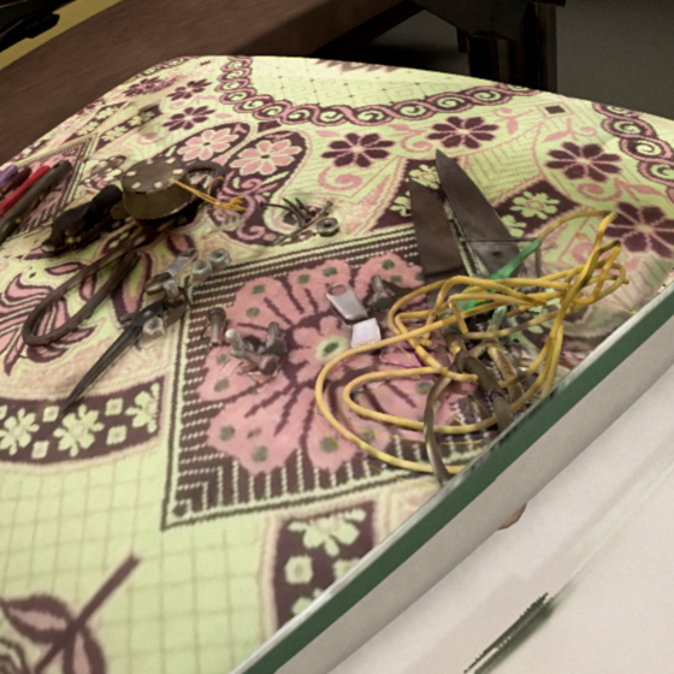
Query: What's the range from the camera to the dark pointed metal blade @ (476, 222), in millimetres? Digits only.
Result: 355
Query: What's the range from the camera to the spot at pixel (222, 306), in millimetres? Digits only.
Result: 353
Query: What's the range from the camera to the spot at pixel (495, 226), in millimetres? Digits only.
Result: 349
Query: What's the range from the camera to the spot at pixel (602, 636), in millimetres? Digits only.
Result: 184
